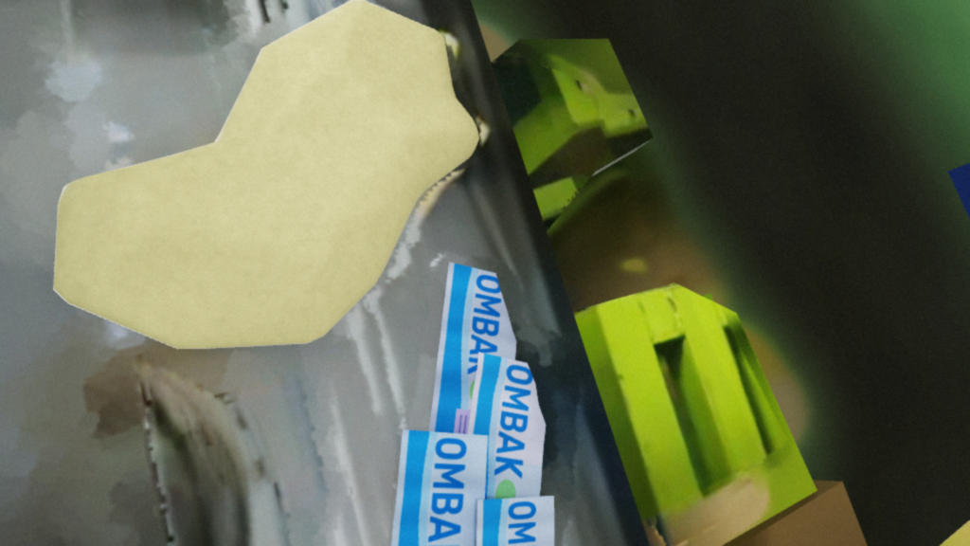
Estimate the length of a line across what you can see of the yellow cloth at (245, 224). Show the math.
Real span ≈ 14.1 cm
Edges: (109, 320), (451, 81)
Apparent span = sqrt((451 - 109)^2 + (320 - 81)^2) = 417 px
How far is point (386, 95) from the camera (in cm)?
19.9
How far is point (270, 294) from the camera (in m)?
0.17
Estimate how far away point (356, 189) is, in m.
0.18
